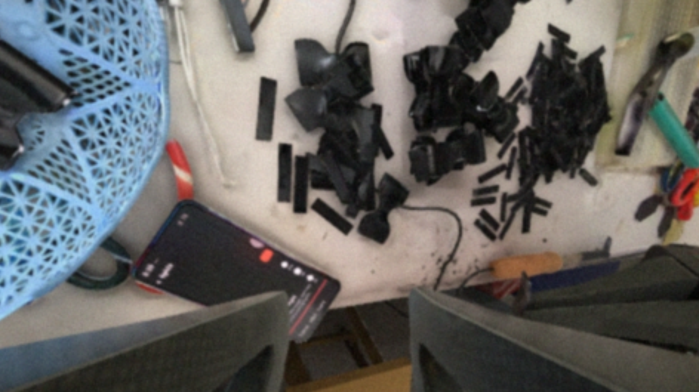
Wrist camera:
What move in the gripper's own frame would carry the fingertips to the black strip at column 339, row 185? A rough figure will do. Answer in a sentence.

Getting the fingertips onto the black strip at column 339, row 185 requires moving 1 cm left, 1 cm up and 19 cm forward.

What move in the gripper's own frame would carry the fingertips to the black bow at column 28, row 95? A rough figure will do. Answer in a sentence.

Getting the fingertips onto the black bow at column 28, row 95 requires moving 18 cm left, 7 cm up and 11 cm forward.

What move in the gripper's own frame would carry the fingertips to the spot at column 556, row 43? A rough figure will do. Answer in a sentence.

Getting the fingertips onto the spot at column 556, row 43 requires moving 23 cm right, 16 cm up and 31 cm forward.

Exercise: find the lateral displacement from the fingertips to the black smartphone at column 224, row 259. A rough figure will do. Answer in a sentence.

Centering the tool tip on the black smartphone calls for a sideways translation of 10 cm left.

Is the tool tip left of the spot at column 424, row 222? (Y/N)

Y.

